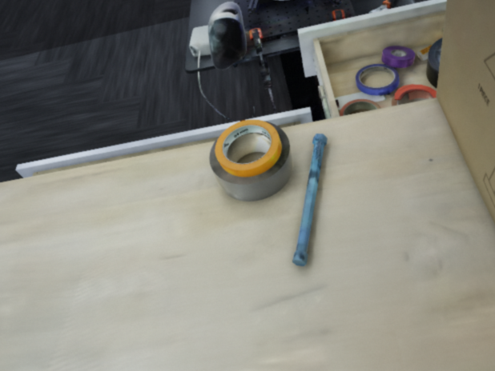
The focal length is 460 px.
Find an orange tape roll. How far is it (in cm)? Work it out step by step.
Position in the image: (247, 169)
Edges: (219, 162), (277, 133)
Size in pixels = √((277 - 219)² + (162 - 133)²) = 65 px
True size ≈ 10.2 cm
Depth = focal length · true size / size in pixels = 460 · 10.2 / 65 = 72.2 cm
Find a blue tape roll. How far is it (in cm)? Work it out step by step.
Position in the image: (374, 92)
Edges: (355, 79), (399, 79)
Size in pixels = 399 - 355 = 44 px
True size ≈ 9.5 cm
Depth = focal length · true size / size in pixels = 460 · 9.5 / 44 = 99.3 cm
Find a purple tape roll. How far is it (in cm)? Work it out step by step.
Position in the image: (392, 54)
Edges: (381, 56), (414, 56)
Size in pixels = 414 - 381 = 33 px
True size ≈ 7.3 cm
Depth = focal length · true size / size in pixels = 460 · 7.3 / 33 = 101.8 cm
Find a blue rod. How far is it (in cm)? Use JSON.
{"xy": [311, 194], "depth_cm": 69.2}
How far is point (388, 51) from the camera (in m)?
1.067
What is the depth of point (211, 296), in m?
0.641
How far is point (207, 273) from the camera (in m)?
0.666
